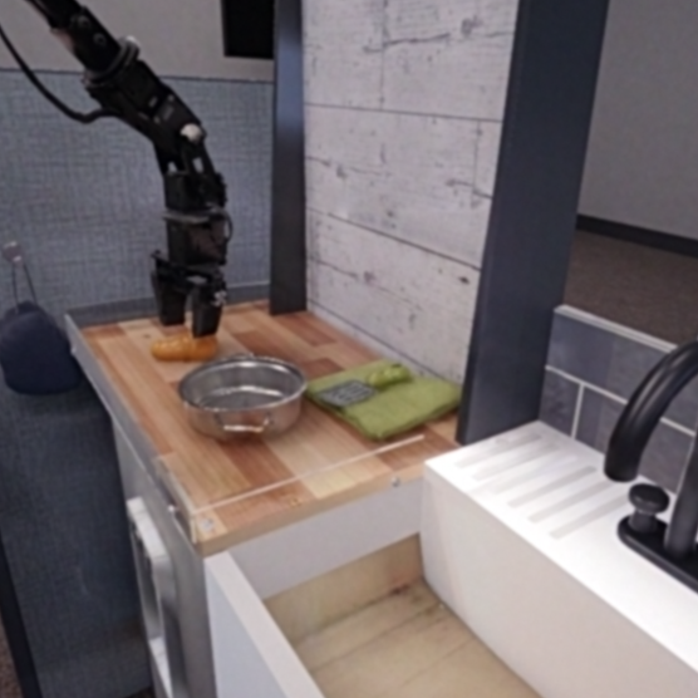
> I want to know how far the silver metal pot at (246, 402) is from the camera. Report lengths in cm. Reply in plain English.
Roughly 52.5 cm from the viewpoint.
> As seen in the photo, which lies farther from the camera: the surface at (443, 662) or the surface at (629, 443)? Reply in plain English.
The surface at (443, 662) is farther.
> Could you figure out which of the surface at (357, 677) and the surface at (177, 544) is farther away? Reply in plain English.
Looks like the surface at (177, 544).
